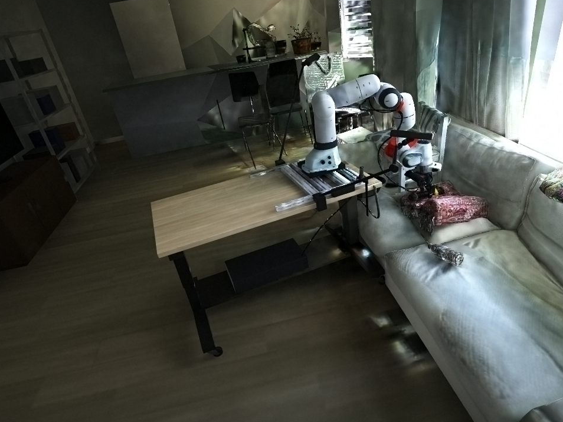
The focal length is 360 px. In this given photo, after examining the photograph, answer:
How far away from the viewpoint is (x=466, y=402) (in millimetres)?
1469

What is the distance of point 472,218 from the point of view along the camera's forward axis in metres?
1.941

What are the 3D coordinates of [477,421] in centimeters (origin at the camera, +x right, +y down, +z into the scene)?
(75.9, 81.7, 141.0)

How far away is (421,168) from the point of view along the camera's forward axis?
205.5cm

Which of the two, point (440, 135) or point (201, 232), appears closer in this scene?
point (201, 232)

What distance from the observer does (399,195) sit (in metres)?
2.252

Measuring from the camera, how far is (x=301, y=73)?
2.364m

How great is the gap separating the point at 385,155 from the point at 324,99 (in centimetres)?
82.6

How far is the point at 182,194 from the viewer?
6.915 ft

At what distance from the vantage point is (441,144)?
2210 millimetres

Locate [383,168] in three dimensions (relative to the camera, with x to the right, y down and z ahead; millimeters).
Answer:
(706, -293, 2513)

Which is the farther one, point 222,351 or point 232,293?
point 232,293

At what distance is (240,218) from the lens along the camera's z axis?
1756 mm

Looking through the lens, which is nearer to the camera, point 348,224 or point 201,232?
point 201,232

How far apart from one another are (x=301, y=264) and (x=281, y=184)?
0.546m

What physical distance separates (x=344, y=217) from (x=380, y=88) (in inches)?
31.53

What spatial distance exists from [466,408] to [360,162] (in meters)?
1.642
